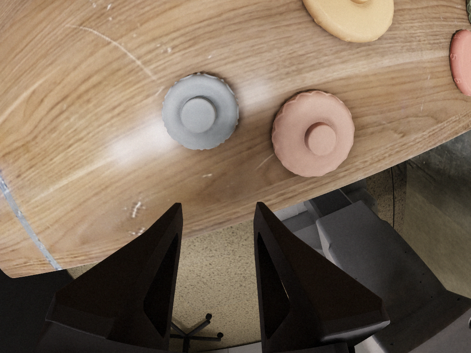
Operator: Compared with the jaws, is the spot at pixel (156, 26) on the left or the right?
Robot: left
Operator: Determine if the end effector, advanced 10 cm along its pointing direction, would still be short of the pink disc located at (307, 119). True or false?
Robot: False
Operator: how far is the spot at pixel (156, 26) in front of gripper along the direction its pointing
Use cm. Digits only.
Robot: 11.2
Operator: How close are the fingertips to the spot at pixel (34, 223), distance-wise (cm)? Digits only.
Robot: 28.5
Operator: Horizontal alignment with the blue grey disc located at (194, 124) requires moving which way, left or right?
Robot: left
Operator: How far forward must the end effector still travel before its fingertips draw even with the blue grey disc located at (194, 124) (cm)? Digits only.
Robot: 7.1
